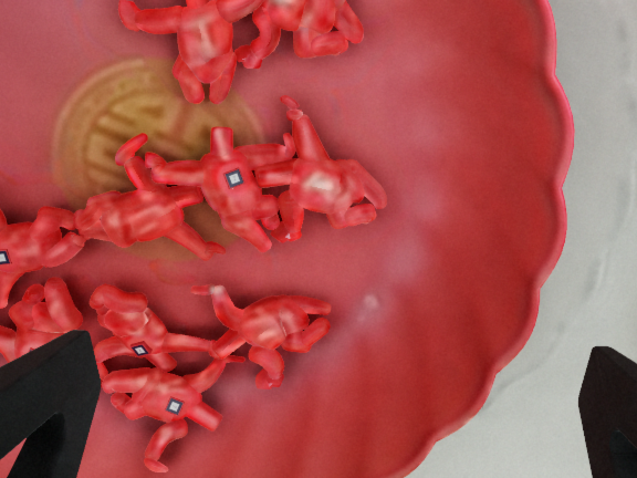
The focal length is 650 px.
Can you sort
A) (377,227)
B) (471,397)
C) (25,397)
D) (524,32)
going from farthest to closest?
1. (377,227)
2. (471,397)
3. (524,32)
4. (25,397)

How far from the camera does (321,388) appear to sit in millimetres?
248

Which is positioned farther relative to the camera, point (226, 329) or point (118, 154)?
point (226, 329)

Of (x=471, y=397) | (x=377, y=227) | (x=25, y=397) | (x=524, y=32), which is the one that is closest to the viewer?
(x=25, y=397)

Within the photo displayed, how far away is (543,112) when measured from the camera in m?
0.18

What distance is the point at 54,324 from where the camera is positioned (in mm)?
235

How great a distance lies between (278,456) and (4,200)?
133mm

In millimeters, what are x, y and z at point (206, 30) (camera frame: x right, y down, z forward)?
(-33, -61, 192)

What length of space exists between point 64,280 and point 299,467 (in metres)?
0.11

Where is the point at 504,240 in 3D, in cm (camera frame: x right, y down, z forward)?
(5.9, 0.1, 20.3)

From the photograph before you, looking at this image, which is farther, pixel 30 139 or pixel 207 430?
pixel 207 430

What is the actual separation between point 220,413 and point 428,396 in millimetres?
84

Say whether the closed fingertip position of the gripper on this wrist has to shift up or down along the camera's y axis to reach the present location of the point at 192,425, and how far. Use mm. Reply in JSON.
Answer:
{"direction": "down", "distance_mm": 49}

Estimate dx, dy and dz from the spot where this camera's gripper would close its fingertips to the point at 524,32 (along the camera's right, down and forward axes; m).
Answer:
(0.050, -0.076, 0.047)

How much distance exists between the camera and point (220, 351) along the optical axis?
23.7 cm

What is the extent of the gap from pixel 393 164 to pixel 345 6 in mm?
56

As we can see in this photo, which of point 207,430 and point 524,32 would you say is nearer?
point 524,32

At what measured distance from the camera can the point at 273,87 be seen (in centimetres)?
21.6

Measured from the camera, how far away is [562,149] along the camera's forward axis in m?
0.18

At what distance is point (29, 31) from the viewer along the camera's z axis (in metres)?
0.21

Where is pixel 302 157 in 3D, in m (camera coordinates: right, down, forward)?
(-0.005, -0.027, 0.215)

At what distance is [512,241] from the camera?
0.20m

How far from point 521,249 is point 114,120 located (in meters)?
0.14

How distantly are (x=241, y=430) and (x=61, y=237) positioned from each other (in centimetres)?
9.7

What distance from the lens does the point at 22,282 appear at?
0.791 feet

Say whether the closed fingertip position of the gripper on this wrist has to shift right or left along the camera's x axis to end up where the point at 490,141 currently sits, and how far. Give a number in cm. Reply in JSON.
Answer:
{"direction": "right", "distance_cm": 4.9}

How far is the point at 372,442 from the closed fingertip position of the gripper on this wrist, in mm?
120
